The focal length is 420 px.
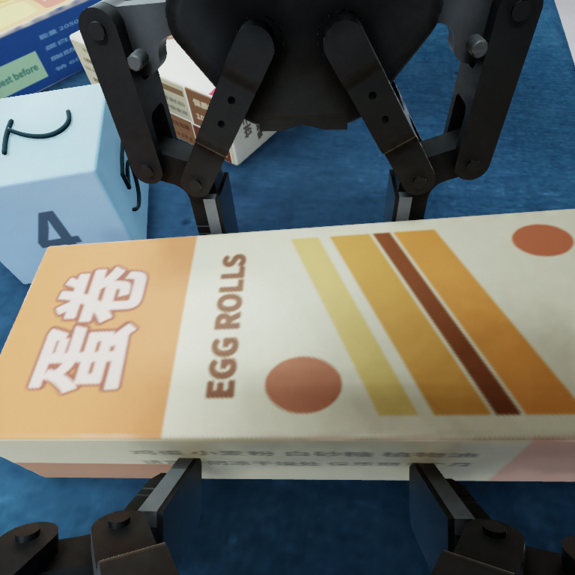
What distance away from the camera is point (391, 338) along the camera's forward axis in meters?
0.137

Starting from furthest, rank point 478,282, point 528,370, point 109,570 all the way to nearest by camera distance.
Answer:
point 478,282, point 528,370, point 109,570

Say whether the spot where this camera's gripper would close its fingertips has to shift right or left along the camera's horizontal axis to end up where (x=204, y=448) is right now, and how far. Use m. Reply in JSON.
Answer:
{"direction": "left", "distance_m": 0.032}

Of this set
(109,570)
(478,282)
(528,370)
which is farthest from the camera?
(478,282)

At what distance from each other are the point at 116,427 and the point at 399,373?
0.294ft

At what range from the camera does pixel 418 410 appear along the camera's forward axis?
12.2 cm

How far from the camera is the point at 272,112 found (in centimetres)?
14.4

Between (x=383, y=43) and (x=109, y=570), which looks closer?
(x=109, y=570)

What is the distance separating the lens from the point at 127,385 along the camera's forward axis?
0.456ft

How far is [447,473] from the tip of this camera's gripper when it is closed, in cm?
5.0

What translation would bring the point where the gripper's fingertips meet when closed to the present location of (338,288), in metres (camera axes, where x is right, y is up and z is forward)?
(0.013, 0.067, 0.011)

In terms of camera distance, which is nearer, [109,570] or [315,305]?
[109,570]

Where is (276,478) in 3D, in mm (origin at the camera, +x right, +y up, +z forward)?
(-4, -72, 158)

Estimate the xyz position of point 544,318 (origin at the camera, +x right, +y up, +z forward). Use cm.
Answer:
(8.3, -1.0, 13.4)

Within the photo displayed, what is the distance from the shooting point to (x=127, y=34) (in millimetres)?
136

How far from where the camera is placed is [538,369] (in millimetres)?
124

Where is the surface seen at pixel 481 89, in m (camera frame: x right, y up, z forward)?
(0.062, 0.063, 0.133)

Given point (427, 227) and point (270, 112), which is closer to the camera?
point (270, 112)

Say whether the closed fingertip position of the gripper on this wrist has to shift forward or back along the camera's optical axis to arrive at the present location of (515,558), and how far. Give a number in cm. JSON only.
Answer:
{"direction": "back", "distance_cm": 5.6}

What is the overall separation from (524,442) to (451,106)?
11.9 cm

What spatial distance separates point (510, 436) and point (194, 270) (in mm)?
120

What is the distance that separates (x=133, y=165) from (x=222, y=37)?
2.33 inches

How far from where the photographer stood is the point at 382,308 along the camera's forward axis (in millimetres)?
144

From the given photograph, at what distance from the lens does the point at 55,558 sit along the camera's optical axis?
9.3 centimetres

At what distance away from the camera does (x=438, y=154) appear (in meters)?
0.155

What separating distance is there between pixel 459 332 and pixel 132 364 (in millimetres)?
110

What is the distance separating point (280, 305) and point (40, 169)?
12.7cm
